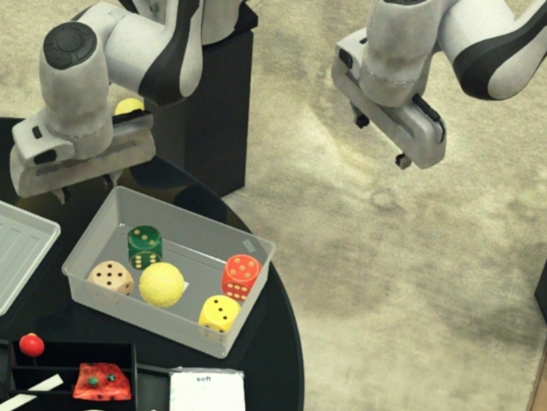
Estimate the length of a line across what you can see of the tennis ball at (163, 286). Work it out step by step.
Actual size ~ 6.2 cm
Endpoints: (142, 275), (181, 295)
Size in the image = sqrt((181 - 142)**2 + (295 - 275)**2) = 44 px
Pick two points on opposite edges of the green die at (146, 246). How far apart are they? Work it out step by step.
Actual size ~ 5.0 cm
Endpoints: (128, 248), (162, 246)
Size in the image = sqrt((162 - 128)**2 + (248 - 246)**2) = 34 px
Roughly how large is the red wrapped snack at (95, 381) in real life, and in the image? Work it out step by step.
Actual size ~ 6.6 cm
Endpoints: (77, 381), (128, 381)
Size in the image = 128 - 77 = 51 px
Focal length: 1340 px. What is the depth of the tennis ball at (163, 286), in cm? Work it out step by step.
Depth = focal length * actual size / size in the image = 1340 * 6.2 / 44 = 188.8 cm
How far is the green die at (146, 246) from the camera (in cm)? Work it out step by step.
Depth = focal length * actual size / size in the image = 1340 * 5.0 / 34 = 197.1 cm
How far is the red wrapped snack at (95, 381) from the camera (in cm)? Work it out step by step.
Depth = focal length * actual size / size in the image = 1340 * 6.6 / 51 = 173.4 cm
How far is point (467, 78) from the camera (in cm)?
162.2
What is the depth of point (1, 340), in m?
1.877
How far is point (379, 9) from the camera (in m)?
1.624
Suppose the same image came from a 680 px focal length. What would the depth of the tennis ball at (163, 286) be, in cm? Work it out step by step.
Depth = focal length * actual size / size in the image = 680 * 6.2 / 44 = 95.8 cm
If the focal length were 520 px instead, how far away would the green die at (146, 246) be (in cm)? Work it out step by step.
Depth = focal length * actual size / size in the image = 520 * 5.0 / 34 = 76.5 cm
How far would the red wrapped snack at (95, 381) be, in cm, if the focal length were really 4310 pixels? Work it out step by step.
Depth = focal length * actual size / size in the image = 4310 * 6.6 / 51 = 557.8 cm
